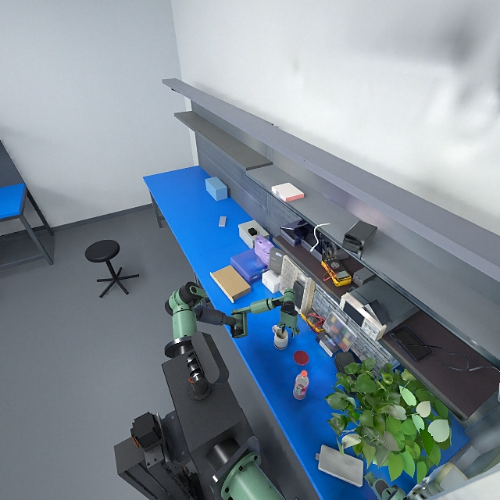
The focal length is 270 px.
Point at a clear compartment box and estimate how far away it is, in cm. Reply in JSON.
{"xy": [331, 325], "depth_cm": 160.8}
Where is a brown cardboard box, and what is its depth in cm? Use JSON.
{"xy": [232, 290], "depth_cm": 192.2}
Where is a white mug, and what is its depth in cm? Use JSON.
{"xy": [281, 341], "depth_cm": 157.1}
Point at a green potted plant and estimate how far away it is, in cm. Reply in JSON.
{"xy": [389, 409], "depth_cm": 109.5}
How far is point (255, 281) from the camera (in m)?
2.038
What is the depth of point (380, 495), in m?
0.837
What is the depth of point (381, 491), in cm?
84.4
